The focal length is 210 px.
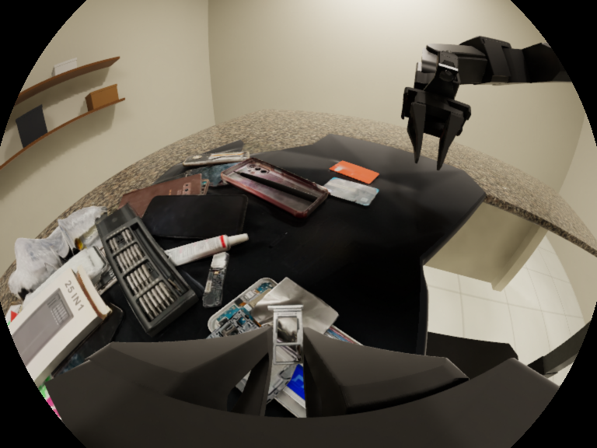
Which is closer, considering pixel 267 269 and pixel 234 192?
pixel 267 269

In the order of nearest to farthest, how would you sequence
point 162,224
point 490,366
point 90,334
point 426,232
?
point 90,334 < point 162,224 < point 426,232 < point 490,366

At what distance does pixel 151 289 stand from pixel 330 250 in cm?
20.0

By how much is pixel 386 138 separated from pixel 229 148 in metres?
0.508

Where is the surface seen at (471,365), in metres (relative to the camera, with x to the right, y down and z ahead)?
(0.640, 0.525, 0.471)

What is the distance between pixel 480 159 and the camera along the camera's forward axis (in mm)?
629

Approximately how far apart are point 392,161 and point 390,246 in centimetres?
30.1

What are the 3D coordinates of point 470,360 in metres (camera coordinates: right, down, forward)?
(0.644, 0.510, 0.489)

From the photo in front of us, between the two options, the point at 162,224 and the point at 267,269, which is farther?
the point at 162,224

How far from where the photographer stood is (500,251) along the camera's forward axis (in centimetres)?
86.5

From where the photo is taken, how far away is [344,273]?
217 mm

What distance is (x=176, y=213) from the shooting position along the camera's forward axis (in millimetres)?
260

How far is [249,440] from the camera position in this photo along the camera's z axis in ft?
0.041

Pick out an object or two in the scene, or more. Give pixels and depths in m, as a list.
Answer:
- grey screwdriver bit case [139,233]: 0.223 m
- white screwdriver box [72,302]: 0.116 m
- silver card [358,193]: 0.323 m
- pink clear phone case [293,210]: 0.276 m
- black screwdriver [305,196]: 0.305 m
- silver sim tray [279,313]: 0.104 m

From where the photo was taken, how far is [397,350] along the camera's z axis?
5.80 inches

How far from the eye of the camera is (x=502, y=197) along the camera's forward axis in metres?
0.380

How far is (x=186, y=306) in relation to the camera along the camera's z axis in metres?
0.168

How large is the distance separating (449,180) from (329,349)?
531 millimetres
